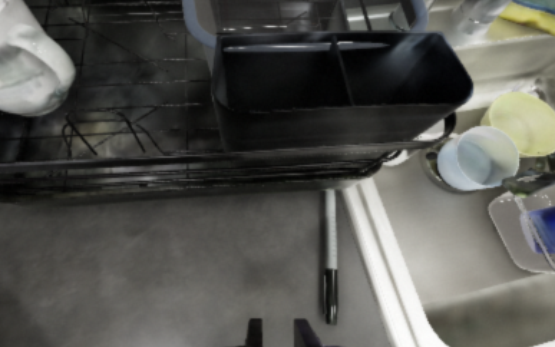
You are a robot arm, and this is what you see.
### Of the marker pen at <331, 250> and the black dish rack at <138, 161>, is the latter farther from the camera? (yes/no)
no

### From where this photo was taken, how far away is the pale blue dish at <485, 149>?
490 millimeters

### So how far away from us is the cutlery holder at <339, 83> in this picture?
170 millimeters

